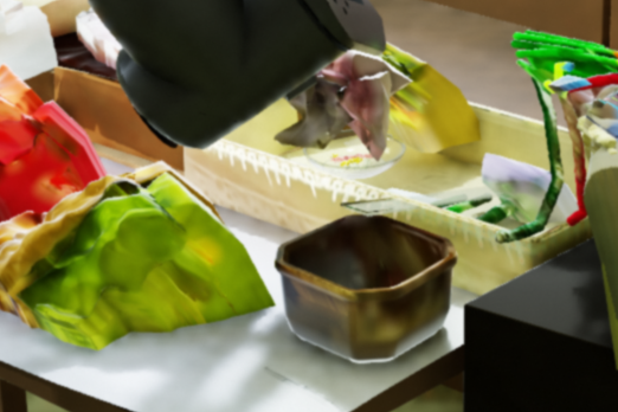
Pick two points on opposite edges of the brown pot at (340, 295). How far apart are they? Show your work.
Physical span ≈ 13.4 cm
Edge pixels: (279, 274), (450, 302)
Apparent span = √((450 - 279)² + (302 - 274)²) = 173 px
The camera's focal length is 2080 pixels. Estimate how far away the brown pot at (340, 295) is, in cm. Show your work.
Depth = focal length · physical span / apparent span = 2080 · 13.4 / 173 = 161.1 cm
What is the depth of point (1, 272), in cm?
160.8
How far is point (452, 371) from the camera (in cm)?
164.2
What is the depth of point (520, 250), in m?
1.632
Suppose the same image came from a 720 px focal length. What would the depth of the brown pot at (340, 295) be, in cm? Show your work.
Depth = focal length · physical span / apparent span = 720 · 13.4 / 173 = 55.8 cm
